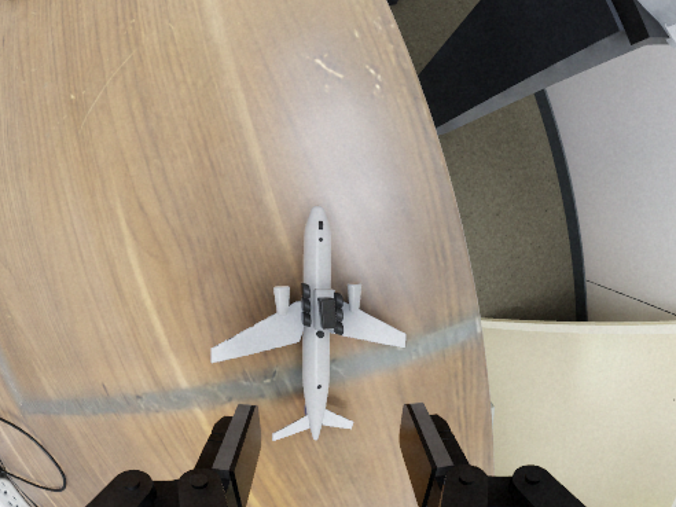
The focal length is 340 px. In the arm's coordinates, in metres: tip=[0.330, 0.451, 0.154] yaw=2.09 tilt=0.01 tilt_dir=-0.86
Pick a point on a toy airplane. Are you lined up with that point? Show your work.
Toy airplane: pixel (324, 309)
Where the gripper would land: (328, 339)
Error right in the image ≈ -0.002 m
Error up in the image ≈ 0.022 m
Image right, in the arm's axes = (cos(yaw), sin(yaw)) = (cos(2.09), sin(2.09)) = (-0.496, 0.868)
Image up, in the arm's axes = (-sin(yaw), cos(yaw)) = (-0.868, -0.496)
Move = error right × image right + error up × image up = -0.002 × (-0.496, 0.868) + 0.022 × (-0.868, -0.496) = (-0.018, -0.013) m
New position = tip + move = (0.330, 0.451) + (-0.018, -0.013) = (0.312, 0.438) m
Length of the move = √((-0.018)² + (-0.013)²) = 0.022 m
Lined up (within 0.02 m)? 0.022 ≥ 0.02, so no
